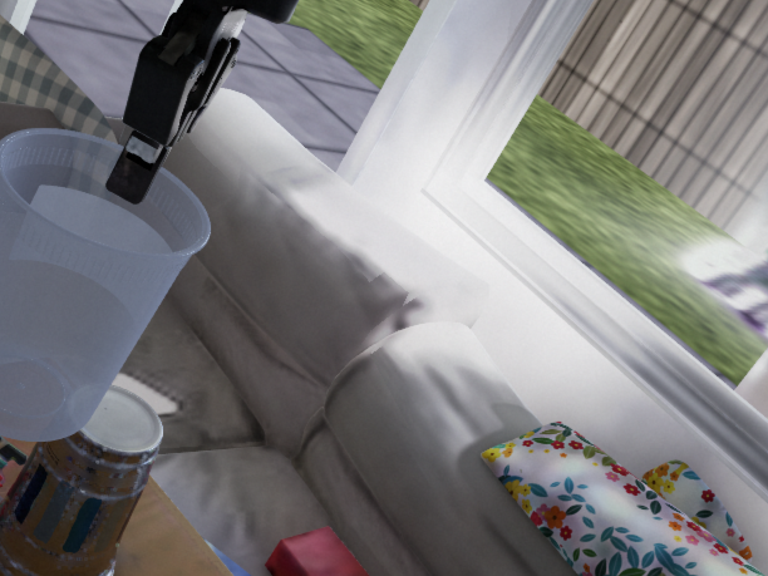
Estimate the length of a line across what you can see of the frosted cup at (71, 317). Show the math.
Physical span ≈ 16.8 cm
Opposite edges: (42, 441), (113, 141)
Apparent span = √((113 − 42)² + (441 − 141)²) = 308 px
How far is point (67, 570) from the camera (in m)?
0.650
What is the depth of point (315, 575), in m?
1.614
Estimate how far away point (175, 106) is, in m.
0.521
